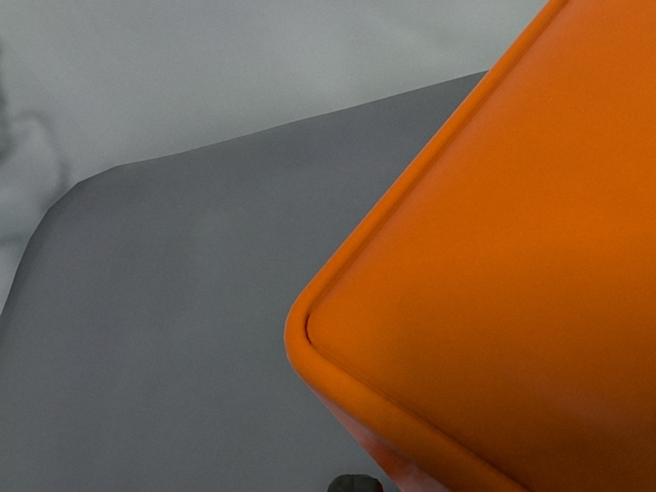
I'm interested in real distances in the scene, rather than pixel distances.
1. Determine the distance from point <121, 47> to point <47, 78>.
3.1cm
2. Determine the distance from point <323, 98> to point <348, 452>.
13.3cm
3. Determine the distance from point <300, 41> to point <228, 394>.
12.0cm
